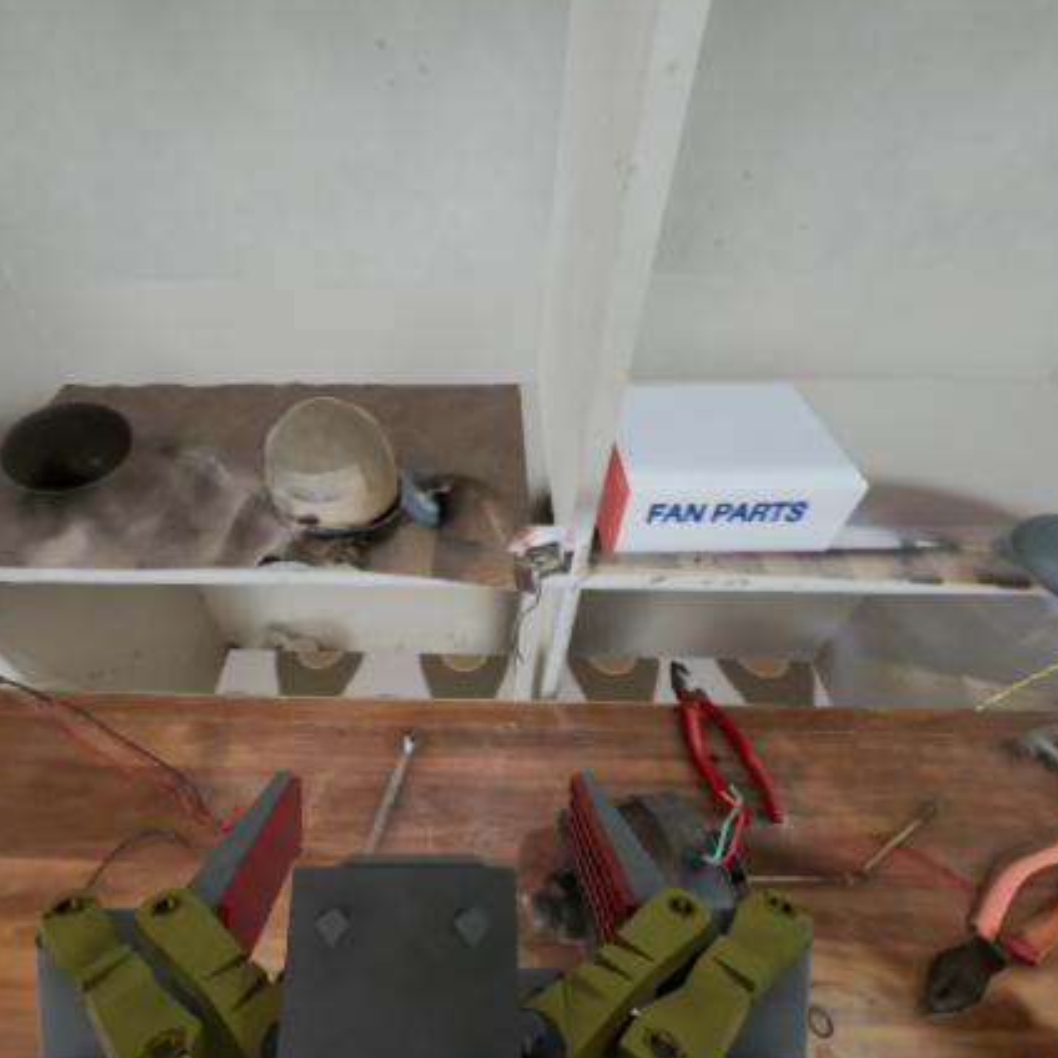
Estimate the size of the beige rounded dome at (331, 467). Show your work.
Physical size ~ 12.3 cm
Edges: (320, 397), (344, 541)
Size in the image = sqrt((344 - 320)**2 + (541 - 397)**2) = 146 px
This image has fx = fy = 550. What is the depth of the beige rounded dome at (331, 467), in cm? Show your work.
Depth = focal length * physical size / size in the image = 550 * 12.3 / 146 = 46.3 cm
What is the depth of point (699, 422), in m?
0.49
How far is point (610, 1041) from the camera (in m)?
0.09
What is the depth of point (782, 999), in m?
0.11
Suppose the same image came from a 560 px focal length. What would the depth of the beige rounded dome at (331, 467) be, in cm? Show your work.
Depth = focal length * physical size / size in the image = 560 * 12.3 / 146 = 47.2 cm
